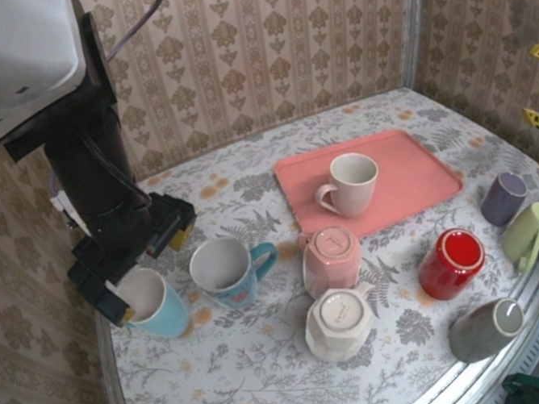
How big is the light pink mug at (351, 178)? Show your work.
Physical size ~ 11.2 cm
Edges: (335, 211), (363, 155)
Size in the image = sqrt((363 - 335)**2 + (211 - 155)**2) = 63 px
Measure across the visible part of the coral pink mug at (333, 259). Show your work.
Physical size ~ 7.8 cm
Edges: (303, 266), (362, 254)
Size in the image = sqrt((362 - 303)**2 + (266 - 254)**2) = 60 px
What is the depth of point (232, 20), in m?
0.553
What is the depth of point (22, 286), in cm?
20.7
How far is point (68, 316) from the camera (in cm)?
28.7
